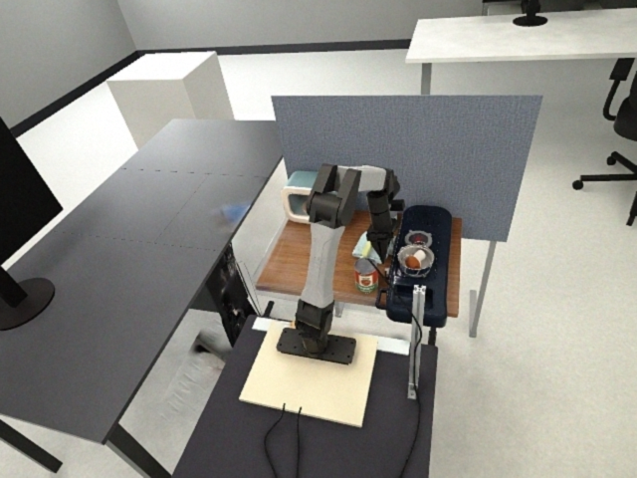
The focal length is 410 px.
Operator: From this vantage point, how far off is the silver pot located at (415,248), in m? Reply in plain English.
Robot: The silver pot located at (415,248) sits about 1.20 m away.
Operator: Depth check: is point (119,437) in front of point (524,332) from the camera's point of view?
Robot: yep
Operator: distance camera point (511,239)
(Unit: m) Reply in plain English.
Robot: I'd say 2.21 m.
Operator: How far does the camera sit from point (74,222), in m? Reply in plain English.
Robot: 1.55 m or so.
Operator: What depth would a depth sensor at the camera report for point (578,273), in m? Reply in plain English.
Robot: Its depth is about 1.99 m.
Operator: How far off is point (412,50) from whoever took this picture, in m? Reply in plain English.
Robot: About 2.45 m from the camera.
